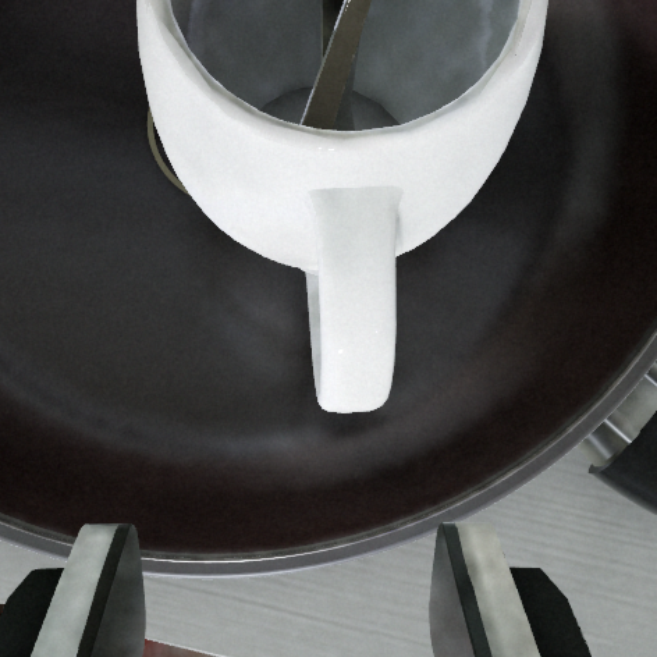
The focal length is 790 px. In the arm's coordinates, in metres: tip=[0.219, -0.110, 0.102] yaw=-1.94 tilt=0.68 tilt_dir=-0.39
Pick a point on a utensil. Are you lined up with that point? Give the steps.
Utensil: at (331, 96)
Where the gripper would land if lowered straight down: (286, 539)
Error right in the picture ≈ 0.012 m
Error up in the picture ≈ 0.118 m
Picture right, in the arm's axes = (cos(yaw), sin(yaw)) = (cos(-1.94), sin(-1.94)) = (-0.361, -0.933)
Picture up, in the arm's axes = (-sin(yaw), cos(yaw)) = (0.933, -0.361)
Move = error right · picture right + error up · picture up = 0.012 · (-0.361, -0.933) + 0.118 · (0.933, -0.361) = (0.106, -0.054) m
New position = tip + move = (0.219, -0.110) + (0.106, -0.054) = (0.325, -0.164) m
Distance to move = √(0.106² + (-0.054)²) = 0.119 m
Lined up (within 0.02 m)? 0.119 ≥ 0.02, so no
